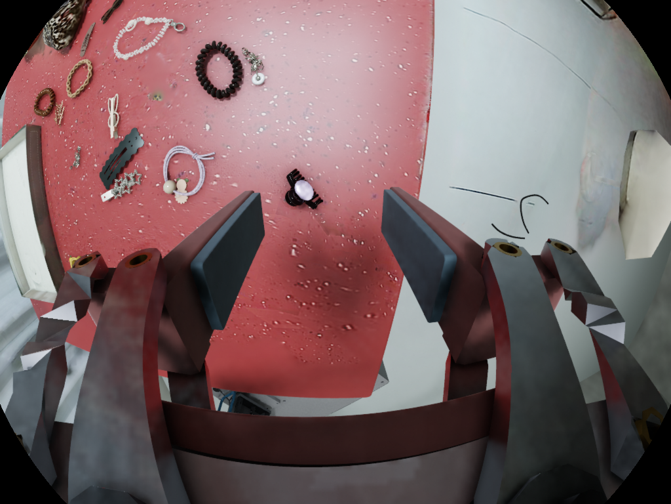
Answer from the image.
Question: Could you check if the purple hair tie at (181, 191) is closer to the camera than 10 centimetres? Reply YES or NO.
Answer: NO

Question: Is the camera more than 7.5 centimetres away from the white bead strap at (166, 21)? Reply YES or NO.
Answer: YES

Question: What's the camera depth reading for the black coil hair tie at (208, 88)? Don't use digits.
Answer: Nineteen centimetres

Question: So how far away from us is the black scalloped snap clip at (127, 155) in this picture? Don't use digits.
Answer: Twenty centimetres

